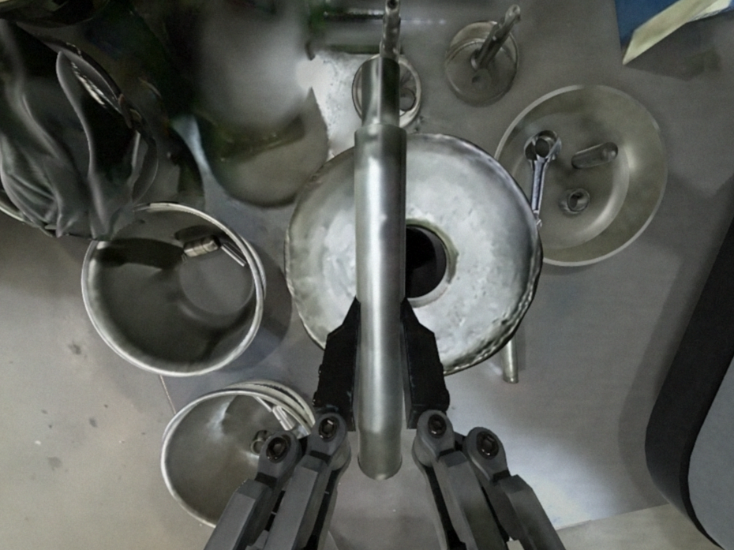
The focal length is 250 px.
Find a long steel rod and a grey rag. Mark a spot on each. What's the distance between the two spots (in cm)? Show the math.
Long steel rod: pixel (383, 219), depth ≈ 10.5 cm
Grey rag: pixel (65, 155), depth ≈ 27.5 cm
Offset in the image plane ≈ 36.1 cm
Depth offset = 27.5 − 10.5 = 17.0 cm
Distance = √(offset in the image plane² + depth offset²) = √(36.1² + 17.0²) = 39.9 cm
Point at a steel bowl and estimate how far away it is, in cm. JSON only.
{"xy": [169, 312], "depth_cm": 36.9}
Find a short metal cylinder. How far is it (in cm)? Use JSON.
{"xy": [203, 243], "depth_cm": 34.7}
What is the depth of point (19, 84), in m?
0.257
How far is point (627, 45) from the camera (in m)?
0.331
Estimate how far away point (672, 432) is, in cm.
31.5
